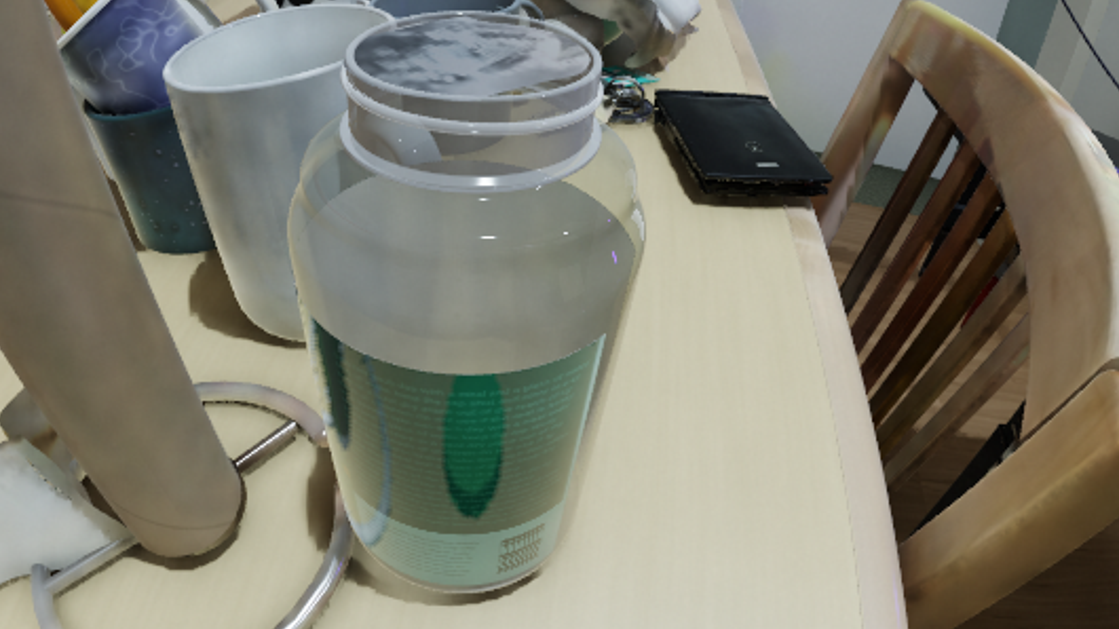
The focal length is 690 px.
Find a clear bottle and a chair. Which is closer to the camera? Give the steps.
Clear bottle: pixel (482, 319), depth ≈ 12.0 cm
Chair: pixel (1065, 497), depth ≈ 16.3 cm
Depths: 12.0 < 16.3
Closer to the camera: clear bottle
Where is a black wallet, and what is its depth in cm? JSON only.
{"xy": [737, 159], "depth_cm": 35.1}
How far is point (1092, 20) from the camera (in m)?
1.065
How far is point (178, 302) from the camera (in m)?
0.306
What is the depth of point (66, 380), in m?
0.144
